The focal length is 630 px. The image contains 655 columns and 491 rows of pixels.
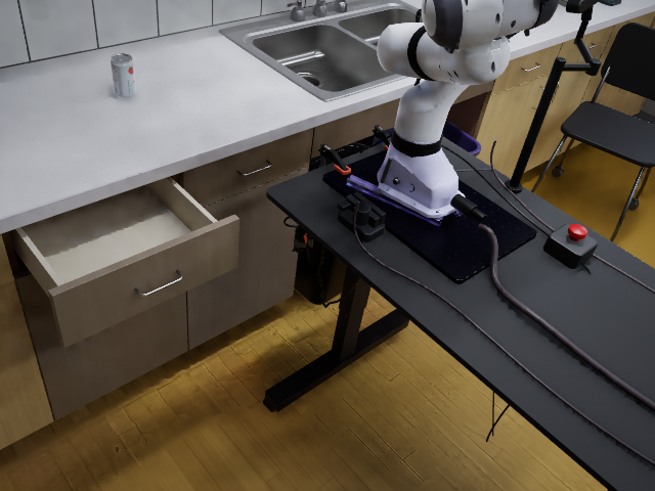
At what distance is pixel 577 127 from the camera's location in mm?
2754

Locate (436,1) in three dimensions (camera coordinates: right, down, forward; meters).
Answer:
(0.168, -0.376, 0.971)

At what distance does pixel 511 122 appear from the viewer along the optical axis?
105.22 inches

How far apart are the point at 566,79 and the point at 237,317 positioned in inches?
71.84

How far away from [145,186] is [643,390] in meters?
1.26

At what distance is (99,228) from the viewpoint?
1.53 meters

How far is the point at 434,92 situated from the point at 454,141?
122.7 centimetres

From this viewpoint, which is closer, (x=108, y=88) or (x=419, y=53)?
(x=419, y=53)

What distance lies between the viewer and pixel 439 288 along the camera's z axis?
1.34m

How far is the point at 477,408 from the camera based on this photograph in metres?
2.13

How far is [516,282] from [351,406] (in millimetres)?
886

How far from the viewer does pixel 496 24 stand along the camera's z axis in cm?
98.5

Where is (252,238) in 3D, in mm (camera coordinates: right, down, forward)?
(-230, -20, 1921)

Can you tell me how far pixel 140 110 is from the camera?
1.65 m

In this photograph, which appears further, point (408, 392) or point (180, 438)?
point (408, 392)

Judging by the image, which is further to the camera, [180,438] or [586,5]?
[180,438]

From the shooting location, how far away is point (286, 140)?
1.77 meters

